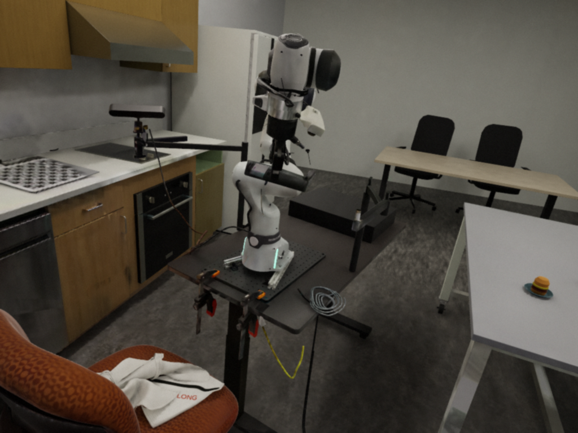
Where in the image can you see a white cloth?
(171, 389)

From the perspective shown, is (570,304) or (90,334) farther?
(90,334)

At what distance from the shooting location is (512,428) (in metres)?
1.823

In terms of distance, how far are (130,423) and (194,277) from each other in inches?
25.83

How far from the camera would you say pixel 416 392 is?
196.9 centimetres

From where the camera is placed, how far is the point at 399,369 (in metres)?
2.112

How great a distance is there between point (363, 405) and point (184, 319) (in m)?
1.141

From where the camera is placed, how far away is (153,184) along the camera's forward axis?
7.517 ft

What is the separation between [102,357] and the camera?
196.2 cm

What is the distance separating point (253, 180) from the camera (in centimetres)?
127.1

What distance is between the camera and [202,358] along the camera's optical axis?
6.643 feet

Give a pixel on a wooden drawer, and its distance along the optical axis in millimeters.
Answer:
(112,198), 1974 millimeters

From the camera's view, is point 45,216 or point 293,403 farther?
point 293,403

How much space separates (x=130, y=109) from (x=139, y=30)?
1.157 metres

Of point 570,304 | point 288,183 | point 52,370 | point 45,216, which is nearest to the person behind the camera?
point 52,370

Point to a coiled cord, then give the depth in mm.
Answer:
[332,300], 1334 mm

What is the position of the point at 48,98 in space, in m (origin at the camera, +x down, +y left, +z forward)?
(-0.684, 1.393, 2.182)

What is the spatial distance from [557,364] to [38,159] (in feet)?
8.125

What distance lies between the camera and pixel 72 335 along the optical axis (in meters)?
1.904

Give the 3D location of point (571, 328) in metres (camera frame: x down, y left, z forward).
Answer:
(0.373, -0.940, 1.255)

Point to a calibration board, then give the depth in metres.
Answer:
(57, 172), 1.908 metres

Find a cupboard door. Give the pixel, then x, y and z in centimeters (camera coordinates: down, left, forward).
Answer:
[206,180], at (-27.8, 64.1, 292.3)
